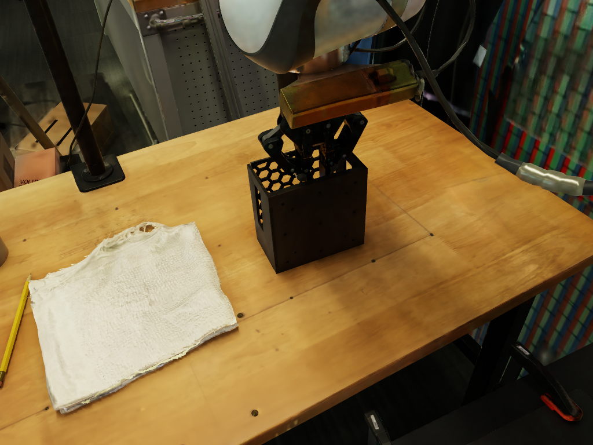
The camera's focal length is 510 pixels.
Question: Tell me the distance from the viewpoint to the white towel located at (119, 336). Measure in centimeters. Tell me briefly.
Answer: The depth is 61.0 centimetres.

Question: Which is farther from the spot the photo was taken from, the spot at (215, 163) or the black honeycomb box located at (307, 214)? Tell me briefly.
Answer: It's the spot at (215, 163).

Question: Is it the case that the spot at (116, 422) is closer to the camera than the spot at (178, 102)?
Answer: yes

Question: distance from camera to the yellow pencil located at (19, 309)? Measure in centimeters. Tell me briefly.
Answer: The yellow pencil located at (19, 309) sits about 65.5 centimetres away.

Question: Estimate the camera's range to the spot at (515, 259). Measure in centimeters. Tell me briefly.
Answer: 68.9 centimetres from the camera.

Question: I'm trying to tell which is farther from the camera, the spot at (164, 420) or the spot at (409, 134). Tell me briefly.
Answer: The spot at (409, 134) lies farther out.

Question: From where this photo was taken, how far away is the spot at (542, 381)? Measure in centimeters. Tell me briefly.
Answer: 63.9 centimetres from the camera.

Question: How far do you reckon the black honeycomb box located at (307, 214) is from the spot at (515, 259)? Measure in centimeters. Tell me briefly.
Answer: Best guess: 29.5 centimetres.

